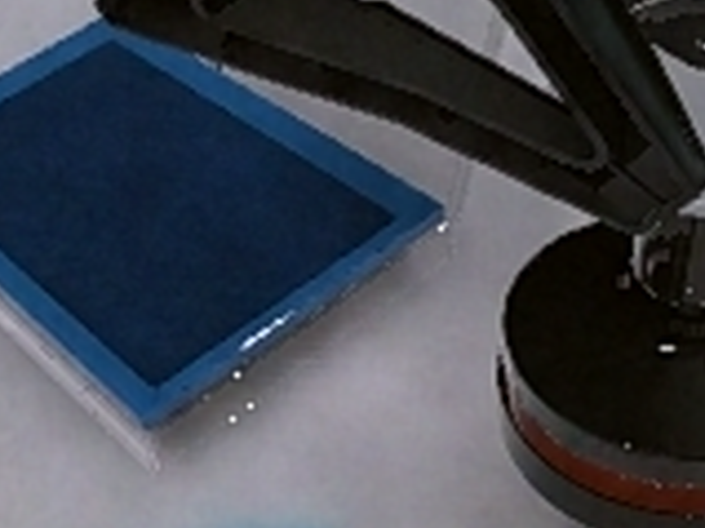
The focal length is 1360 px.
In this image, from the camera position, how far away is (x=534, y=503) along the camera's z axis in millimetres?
262

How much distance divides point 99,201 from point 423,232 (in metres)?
0.079

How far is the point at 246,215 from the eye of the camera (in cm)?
31.1

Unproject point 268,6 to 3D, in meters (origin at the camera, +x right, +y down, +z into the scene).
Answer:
(-0.012, -0.035, 0.184)

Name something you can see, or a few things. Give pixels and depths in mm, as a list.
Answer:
- clear handled stamp (609,392): 201 mm

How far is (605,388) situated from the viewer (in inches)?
7.95

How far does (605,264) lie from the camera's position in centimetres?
21.9

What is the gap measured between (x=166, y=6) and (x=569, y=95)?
2.41 inches

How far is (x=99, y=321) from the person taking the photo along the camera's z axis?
29.1 centimetres

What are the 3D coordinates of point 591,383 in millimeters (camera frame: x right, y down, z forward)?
(34, 17, 203)

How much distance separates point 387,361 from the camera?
0.958 feet

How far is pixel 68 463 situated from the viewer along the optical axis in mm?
281

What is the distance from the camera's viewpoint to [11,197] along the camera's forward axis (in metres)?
0.327
